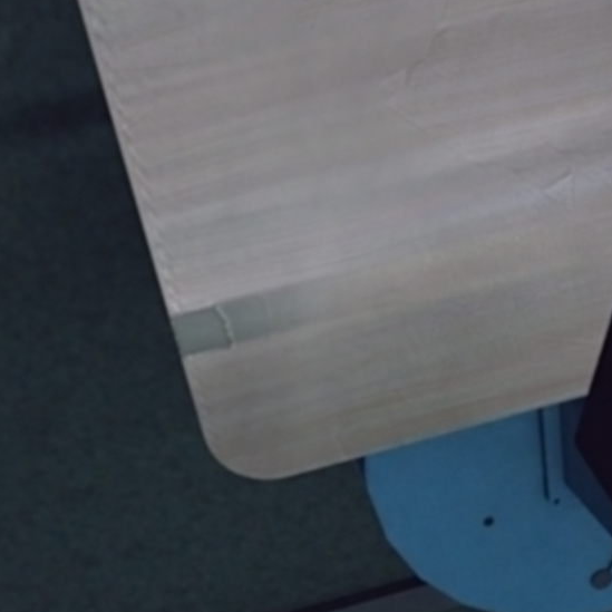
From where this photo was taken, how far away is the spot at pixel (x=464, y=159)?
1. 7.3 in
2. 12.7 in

2

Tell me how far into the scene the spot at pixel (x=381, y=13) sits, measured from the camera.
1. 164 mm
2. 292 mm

2

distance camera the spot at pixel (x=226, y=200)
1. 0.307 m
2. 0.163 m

1

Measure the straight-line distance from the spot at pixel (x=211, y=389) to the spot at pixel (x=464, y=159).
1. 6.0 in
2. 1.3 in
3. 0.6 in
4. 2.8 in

1

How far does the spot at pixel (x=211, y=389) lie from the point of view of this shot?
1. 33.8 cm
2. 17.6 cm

1

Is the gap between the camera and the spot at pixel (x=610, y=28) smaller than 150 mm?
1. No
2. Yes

1

